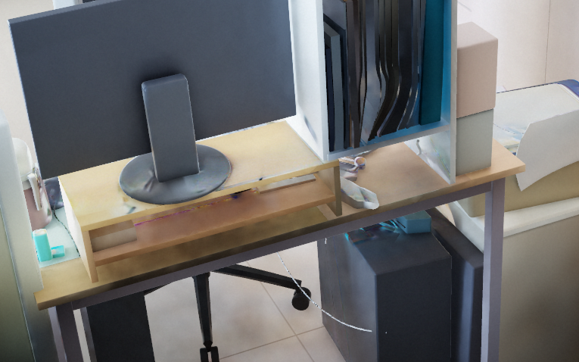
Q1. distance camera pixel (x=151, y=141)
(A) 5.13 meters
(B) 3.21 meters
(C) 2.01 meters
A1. C

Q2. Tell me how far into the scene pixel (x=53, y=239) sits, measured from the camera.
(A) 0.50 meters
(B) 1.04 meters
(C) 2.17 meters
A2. C

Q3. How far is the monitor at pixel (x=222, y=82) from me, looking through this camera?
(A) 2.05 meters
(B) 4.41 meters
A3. A

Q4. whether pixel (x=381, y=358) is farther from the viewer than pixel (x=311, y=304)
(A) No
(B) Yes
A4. A

